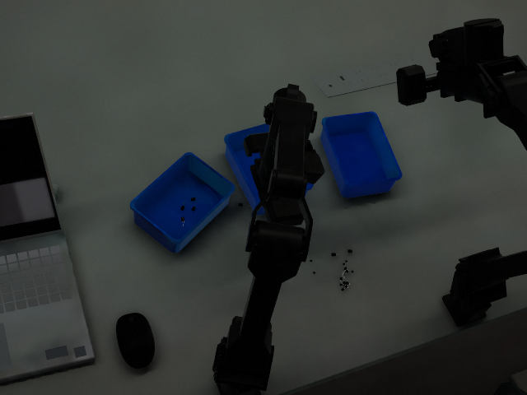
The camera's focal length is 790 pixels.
The black computer mouse: how wide? Reply in plain English.
Answer: 0.2 ft
The blue plastic bin seen at (370, 151): how wide? Reply in plain English.
Answer: 0.4 ft
Who is nearer to the camera, the blue plastic bin seen at (370, 151) or the black computer mouse? Reply in plain English.
Answer: The nearer one is the black computer mouse.
